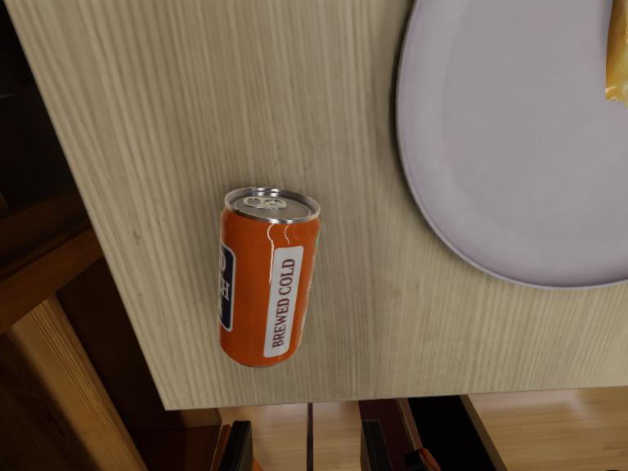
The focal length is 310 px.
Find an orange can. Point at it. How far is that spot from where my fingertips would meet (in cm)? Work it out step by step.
Where the fingertips would meet: at (307, 434), depth ~ 13.1 cm
Orange can: at (250, 235), depth ~ 15.7 cm
Forward = object depth - fingertip depth = 15.7 - 13.1 = 2.6 cm
Right of the fingertips ~ -2.9 cm
Down from the fingertips ~ -8.3 cm
Straight-line distance = sqrt(forward**2 + right**2 + down**2) = sqrt(2.6**2 + (-2.9)**2 + (-8.3)**2) = 9.2 cm
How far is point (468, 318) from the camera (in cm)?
25.0
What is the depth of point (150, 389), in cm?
107.9
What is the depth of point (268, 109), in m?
0.19
